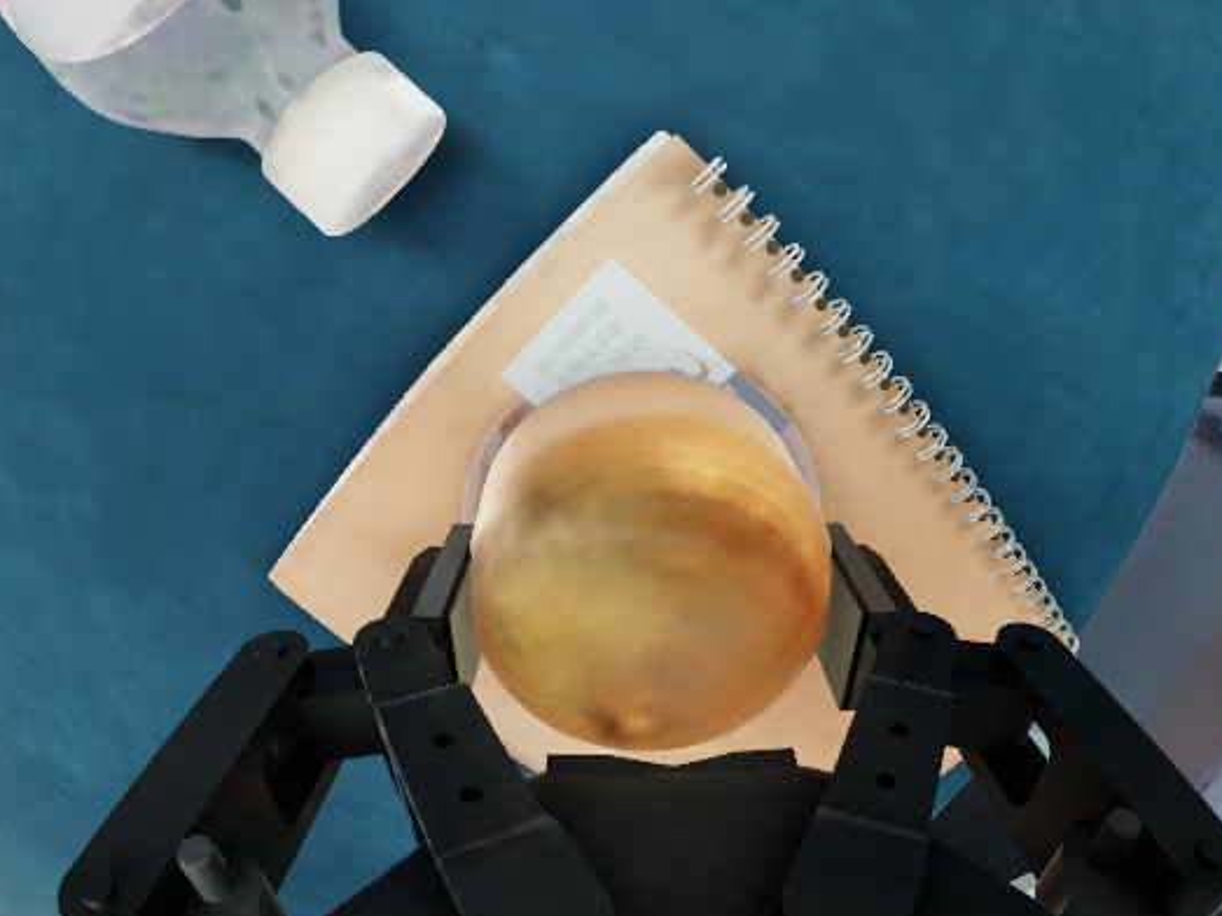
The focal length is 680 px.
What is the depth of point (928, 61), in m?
0.13
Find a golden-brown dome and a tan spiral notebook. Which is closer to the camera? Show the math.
Golden-brown dome: pixel (706, 613), depth ≈ 11.2 cm
Tan spiral notebook: pixel (734, 311), depth ≈ 14.3 cm
Compare the depths: 11.2 < 14.3
Closer: golden-brown dome
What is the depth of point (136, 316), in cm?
14.6
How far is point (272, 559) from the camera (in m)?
0.17
